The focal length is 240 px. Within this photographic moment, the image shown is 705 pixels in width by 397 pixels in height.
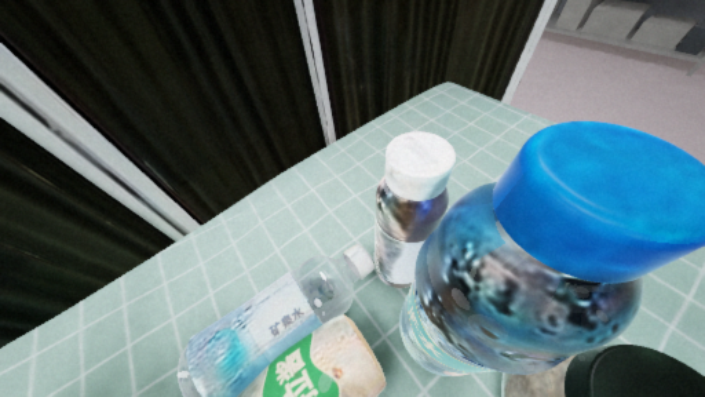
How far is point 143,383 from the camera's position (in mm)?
205

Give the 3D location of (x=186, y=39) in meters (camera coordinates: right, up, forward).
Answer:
(-0.289, 0.277, 0.423)

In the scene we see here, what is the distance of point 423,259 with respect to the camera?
11.4 centimetres

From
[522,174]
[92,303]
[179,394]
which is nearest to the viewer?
[522,174]

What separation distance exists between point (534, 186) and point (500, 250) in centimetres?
2.4

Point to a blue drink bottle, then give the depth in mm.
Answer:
(481,301), 76 mm

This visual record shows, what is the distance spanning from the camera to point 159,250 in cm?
59.9

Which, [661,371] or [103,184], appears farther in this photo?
[103,184]

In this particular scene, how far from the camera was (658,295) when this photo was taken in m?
0.217

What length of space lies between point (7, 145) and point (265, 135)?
0.400 meters

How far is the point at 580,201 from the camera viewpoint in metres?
0.051

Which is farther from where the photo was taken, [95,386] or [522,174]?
[95,386]

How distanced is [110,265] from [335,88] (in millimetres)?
691

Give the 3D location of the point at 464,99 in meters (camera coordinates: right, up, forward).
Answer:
(0.198, 0.174, 0.429)

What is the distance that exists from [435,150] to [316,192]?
0.207m

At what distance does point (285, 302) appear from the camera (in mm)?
183

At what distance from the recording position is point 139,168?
0.482 metres

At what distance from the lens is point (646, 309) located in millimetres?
211
